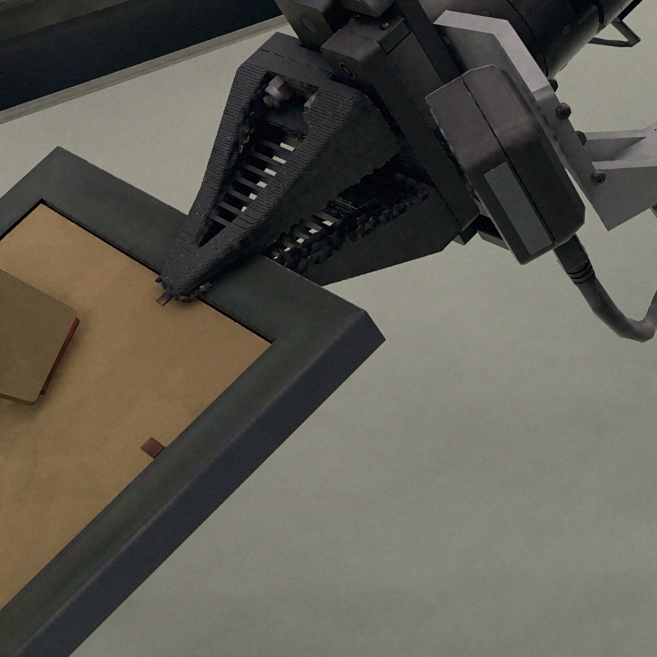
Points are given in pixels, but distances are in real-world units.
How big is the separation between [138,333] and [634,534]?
0.219 metres

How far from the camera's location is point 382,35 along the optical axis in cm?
48.0

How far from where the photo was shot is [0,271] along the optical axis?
1.691 ft

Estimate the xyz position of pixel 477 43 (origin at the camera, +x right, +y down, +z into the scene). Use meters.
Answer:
(0.042, -0.080, 0.483)

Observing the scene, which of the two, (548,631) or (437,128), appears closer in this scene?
(437,128)

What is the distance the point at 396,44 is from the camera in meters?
0.484

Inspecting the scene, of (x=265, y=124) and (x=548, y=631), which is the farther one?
(x=548, y=631)

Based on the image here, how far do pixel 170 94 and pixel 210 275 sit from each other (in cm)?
42.0

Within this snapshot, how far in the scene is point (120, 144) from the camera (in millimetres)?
855

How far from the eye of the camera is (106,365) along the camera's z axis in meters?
0.500

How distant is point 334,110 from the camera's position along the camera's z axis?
0.488 m

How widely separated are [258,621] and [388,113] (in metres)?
0.188

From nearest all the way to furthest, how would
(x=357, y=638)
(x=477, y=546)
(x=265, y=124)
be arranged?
(x=265, y=124) → (x=357, y=638) → (x=477, y=546)

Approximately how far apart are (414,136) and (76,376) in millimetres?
120

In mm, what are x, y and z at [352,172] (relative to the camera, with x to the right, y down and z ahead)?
(7, -44, 492)

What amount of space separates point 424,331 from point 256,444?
0.945ft

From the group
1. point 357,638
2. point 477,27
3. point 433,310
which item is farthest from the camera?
point 433,310

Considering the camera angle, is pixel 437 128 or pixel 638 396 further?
pixel 638 396

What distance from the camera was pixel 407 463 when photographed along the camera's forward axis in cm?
65.5

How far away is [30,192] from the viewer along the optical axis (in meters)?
0.594

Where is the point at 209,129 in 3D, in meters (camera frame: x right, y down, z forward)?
(-0.060, -0.101, 0.872)

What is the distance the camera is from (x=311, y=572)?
60.2 centimetres
